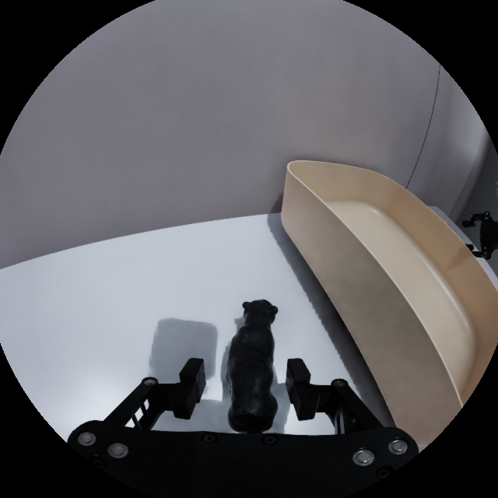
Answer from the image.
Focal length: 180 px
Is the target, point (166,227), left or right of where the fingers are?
left
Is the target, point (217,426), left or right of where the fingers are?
left
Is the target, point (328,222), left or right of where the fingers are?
right
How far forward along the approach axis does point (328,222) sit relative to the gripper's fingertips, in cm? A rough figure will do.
4 centimeters
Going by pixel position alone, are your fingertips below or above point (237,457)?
above
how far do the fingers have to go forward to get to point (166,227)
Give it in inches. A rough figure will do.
5 inches
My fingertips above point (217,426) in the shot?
yes
